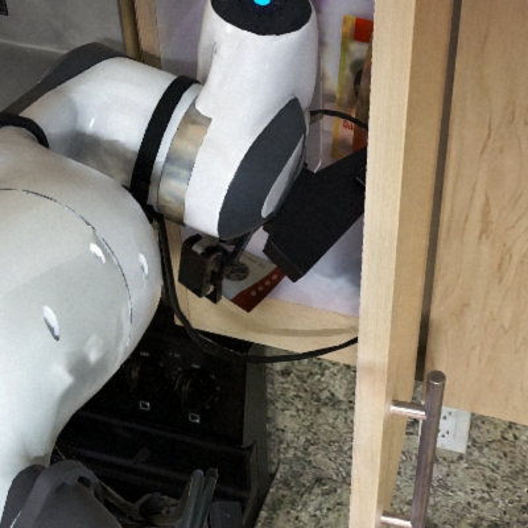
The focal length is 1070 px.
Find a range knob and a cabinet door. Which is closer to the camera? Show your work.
Range knob: at (197, 384), depth ≈ 139.8 cm
Cabinet door: at (416, 126), depth ≈ 57.6 cm
Depths: 57.6 < 139.8
Answer: cabinet door
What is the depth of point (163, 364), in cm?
142.3
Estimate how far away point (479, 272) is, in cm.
87.8
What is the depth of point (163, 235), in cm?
73.7
